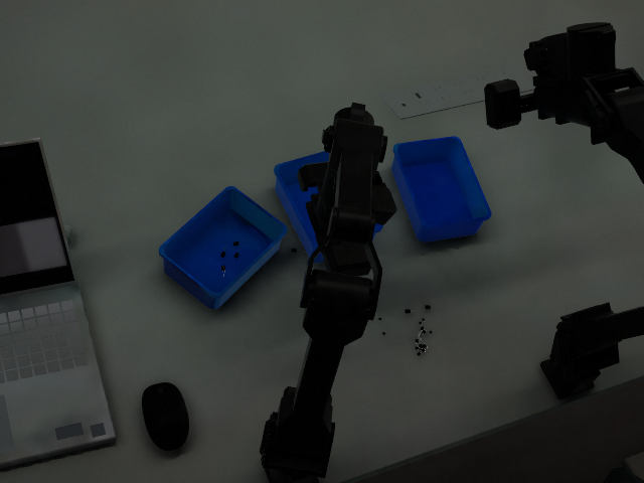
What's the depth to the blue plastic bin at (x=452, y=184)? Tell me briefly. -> Depth: 5.4 feet.
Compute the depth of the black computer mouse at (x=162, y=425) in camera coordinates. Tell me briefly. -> Roughly 4.3 feet from the viewpoint.
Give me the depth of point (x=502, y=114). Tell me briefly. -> The camera is 4.3 feet from point (x=502, y=114).
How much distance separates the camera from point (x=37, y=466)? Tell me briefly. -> Close to 4.2 feet.
